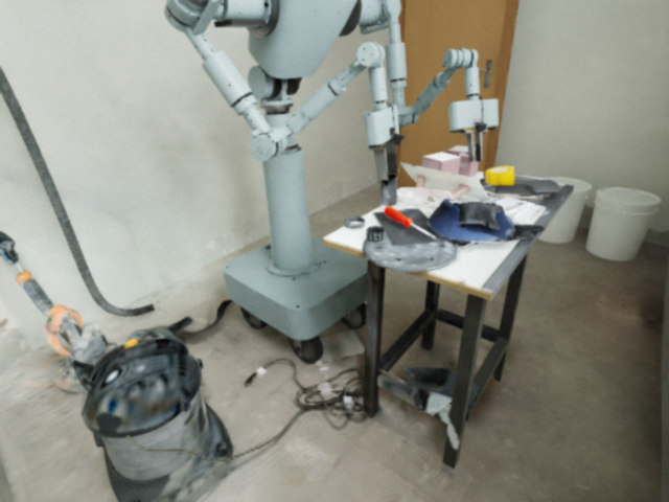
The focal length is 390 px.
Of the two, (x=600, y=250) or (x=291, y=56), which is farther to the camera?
(x=600, y=250)

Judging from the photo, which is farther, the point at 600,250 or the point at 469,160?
the point at 600,250

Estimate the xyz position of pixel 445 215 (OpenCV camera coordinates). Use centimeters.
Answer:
(27.8, -8.7, 96.6)

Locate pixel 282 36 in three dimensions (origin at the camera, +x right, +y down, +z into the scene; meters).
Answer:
(-0.151, -0.628, 1.131)

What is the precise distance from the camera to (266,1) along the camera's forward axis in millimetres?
1039

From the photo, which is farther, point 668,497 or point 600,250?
point 600,250

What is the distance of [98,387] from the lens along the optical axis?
1.029m

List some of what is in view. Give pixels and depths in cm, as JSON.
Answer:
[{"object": "sandpaper sheet", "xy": [550, 185], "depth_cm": 116.7}, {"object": "black tube", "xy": [388, 188], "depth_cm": 111.2}, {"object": "white board", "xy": [463, 183], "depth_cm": 108.6}, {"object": "dark grey angular scrap", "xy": [439, 386], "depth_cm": 123.8}, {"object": "long reach wall sander", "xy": [60, 316], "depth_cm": 151.2}, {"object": "grey ribbed hose", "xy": [90, 280], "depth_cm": 177.9}]

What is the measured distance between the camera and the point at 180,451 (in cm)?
108.1

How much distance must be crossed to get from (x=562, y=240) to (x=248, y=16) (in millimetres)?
2341

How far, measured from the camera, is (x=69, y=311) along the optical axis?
5.100ft

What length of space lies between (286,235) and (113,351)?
736mm

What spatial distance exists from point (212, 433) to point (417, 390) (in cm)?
68.3

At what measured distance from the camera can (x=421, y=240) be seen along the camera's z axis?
0.913 meters

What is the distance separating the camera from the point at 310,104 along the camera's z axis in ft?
3.412

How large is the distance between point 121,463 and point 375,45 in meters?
1.323

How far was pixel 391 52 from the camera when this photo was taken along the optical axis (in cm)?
141.7

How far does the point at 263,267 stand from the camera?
171.7cm
